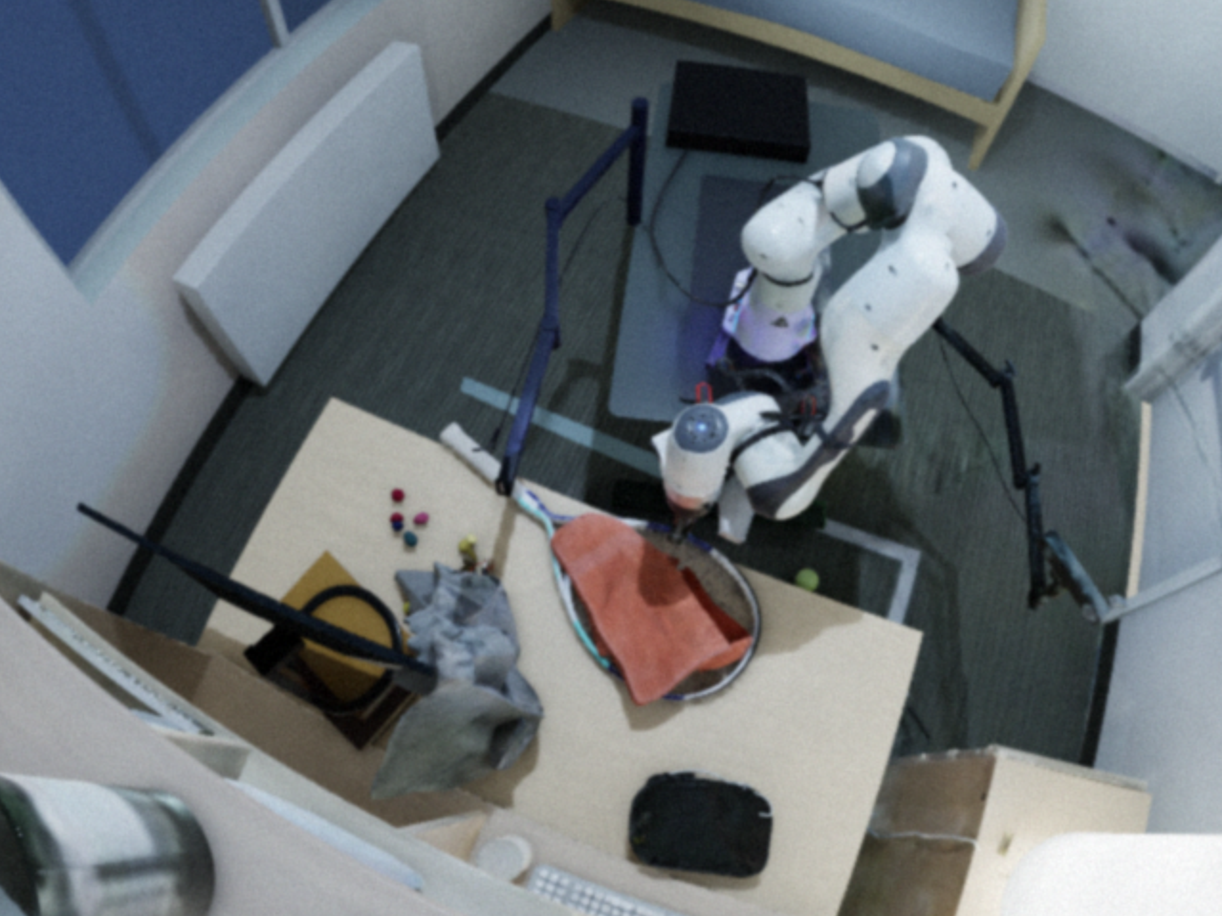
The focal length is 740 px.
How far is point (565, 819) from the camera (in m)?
1.07
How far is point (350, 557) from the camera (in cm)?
120.1
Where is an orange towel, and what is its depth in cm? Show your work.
Pixel: (658, 635)
Edges: (593, 634), (688, 566)
Span in pixels = √((688 - 593)² + (634 - 566)²) = 117 px
Real span ≈ 19.7 cm
Depth = focal length × real span / span in pixels = 740 × 19.7 / 117 = 124.6 cm
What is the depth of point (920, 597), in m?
2.10
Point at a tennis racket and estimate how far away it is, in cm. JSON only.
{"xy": [689, 697], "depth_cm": 116.6}
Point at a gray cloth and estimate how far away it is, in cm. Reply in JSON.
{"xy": [425, 750], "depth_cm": 79.3}
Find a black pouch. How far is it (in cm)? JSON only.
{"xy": [687, 817], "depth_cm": 104.6}
